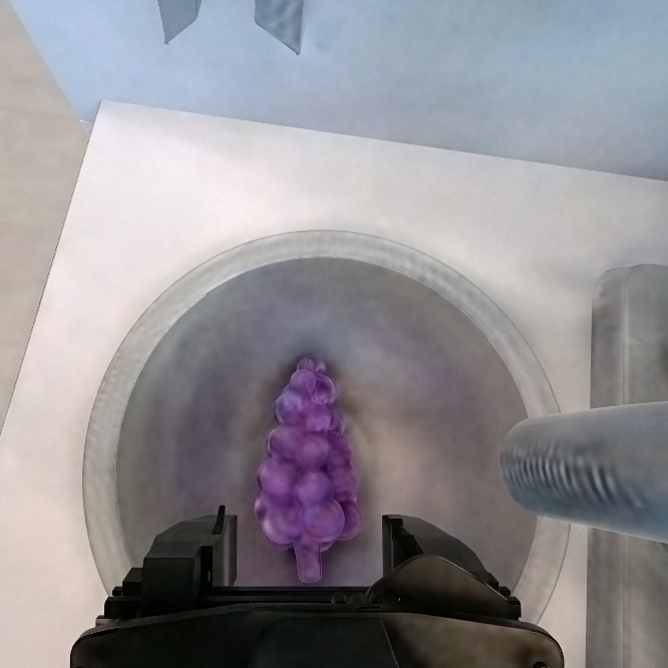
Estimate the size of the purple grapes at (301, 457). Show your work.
True span ≈ 7.6 cm
Edges: (292, 375), (316, 581)
Span in pixels = √((316 − 292)² + (581 − 375)²) = 207 px
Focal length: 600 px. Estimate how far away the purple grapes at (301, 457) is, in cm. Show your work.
Distance = focal length × true span / span in pixels = 600 × 7.6 / 207 = 22.0 cm
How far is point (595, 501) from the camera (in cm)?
8.6
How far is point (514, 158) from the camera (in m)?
0.234
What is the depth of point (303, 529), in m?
0.218
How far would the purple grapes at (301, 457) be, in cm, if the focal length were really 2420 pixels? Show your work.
Distance = focal length × true span / span in pixels = 2420 × 7.6 / 207 = 88.9 cm
